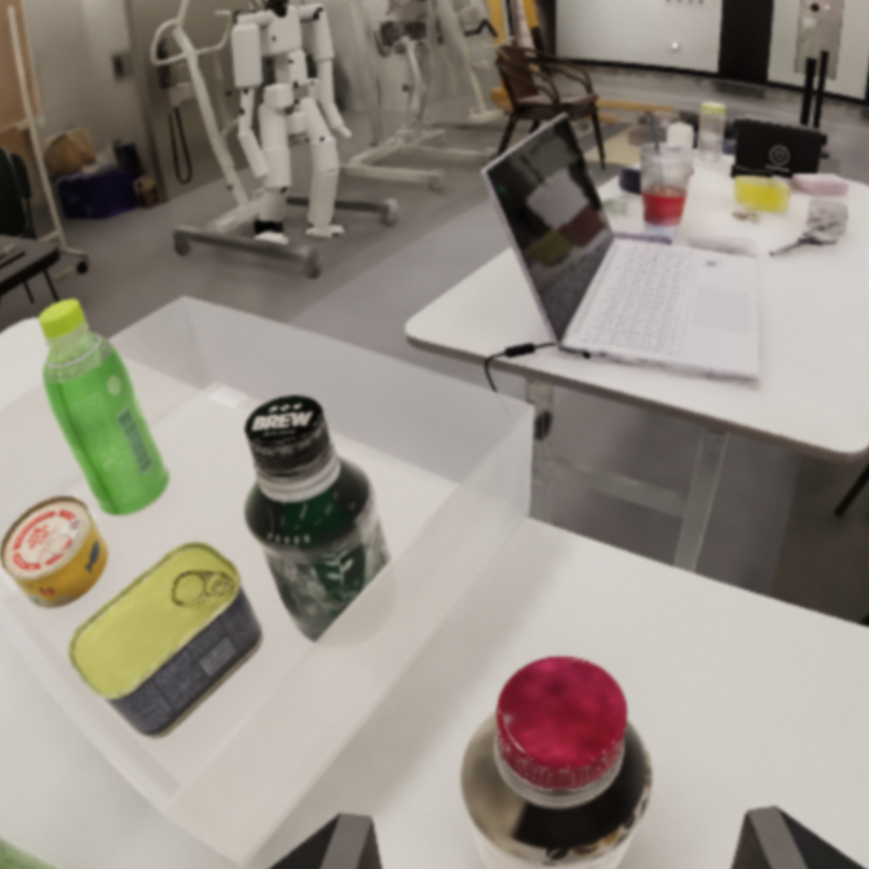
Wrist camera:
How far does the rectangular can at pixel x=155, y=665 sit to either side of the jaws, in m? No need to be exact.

left: 0.18 meters

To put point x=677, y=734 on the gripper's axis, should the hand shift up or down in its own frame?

down

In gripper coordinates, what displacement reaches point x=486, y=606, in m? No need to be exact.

left: 0.03 meters, then down: 0.05 meters, then forward: 0.23 meters

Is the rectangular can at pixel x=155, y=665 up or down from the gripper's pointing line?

down

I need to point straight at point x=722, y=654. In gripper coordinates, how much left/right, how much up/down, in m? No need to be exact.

right: 0.10 meters, then down: 0.07 meters

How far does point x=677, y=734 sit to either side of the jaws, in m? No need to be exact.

right: 0.07 meters

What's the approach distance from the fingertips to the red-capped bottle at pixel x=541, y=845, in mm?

46 millimeters

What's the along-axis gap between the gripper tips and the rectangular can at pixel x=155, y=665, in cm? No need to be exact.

13 centimeters

